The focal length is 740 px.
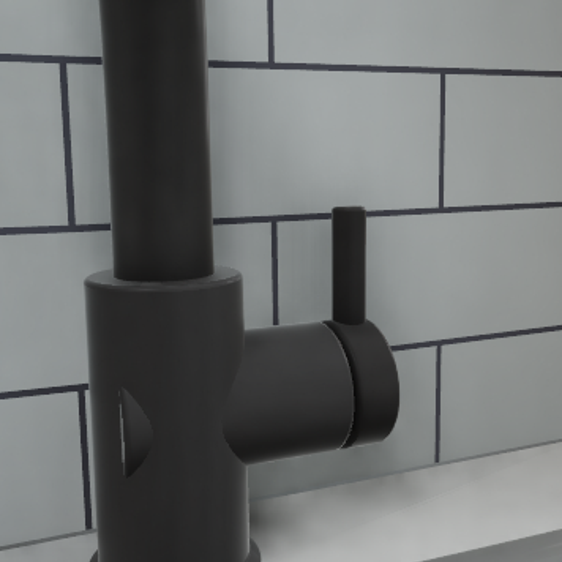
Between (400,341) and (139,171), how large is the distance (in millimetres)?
98

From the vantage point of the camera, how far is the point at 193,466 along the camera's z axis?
0.141 m

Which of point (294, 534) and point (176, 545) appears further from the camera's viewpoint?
point (294, 534)

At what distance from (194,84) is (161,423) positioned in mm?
64

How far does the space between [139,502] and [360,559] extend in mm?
55

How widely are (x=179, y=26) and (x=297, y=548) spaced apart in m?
0.116

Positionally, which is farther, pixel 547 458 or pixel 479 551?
pixel 547 458

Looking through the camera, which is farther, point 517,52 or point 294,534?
point 517,52

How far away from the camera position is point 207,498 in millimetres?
143

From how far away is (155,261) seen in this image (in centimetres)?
13.9

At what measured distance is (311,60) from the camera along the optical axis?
0.184 metres

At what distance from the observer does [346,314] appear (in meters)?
0.164

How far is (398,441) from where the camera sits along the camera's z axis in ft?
0.690

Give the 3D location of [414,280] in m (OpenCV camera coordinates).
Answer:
(0.037, 0.000, 0.205)

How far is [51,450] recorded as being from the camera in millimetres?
173

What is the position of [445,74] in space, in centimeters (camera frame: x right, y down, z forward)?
(4.4, -5.5, 19.9)

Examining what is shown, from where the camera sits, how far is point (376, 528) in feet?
0.594
